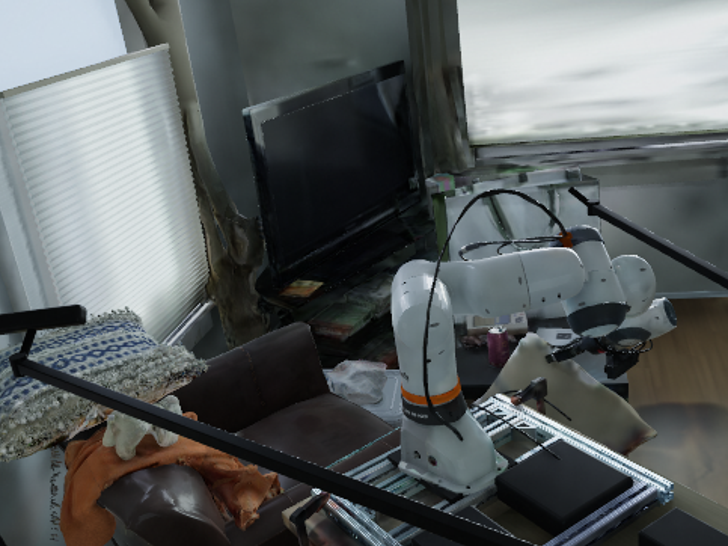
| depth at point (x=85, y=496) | 1.60 m. |
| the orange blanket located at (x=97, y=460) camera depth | 1.64 m. |
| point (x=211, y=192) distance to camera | 3.12 m. |
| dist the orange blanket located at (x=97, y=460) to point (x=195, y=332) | 1.67 m. |
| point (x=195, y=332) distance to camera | 3.30 m. |
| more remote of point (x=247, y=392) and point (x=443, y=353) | Point (x=247, y=392). |
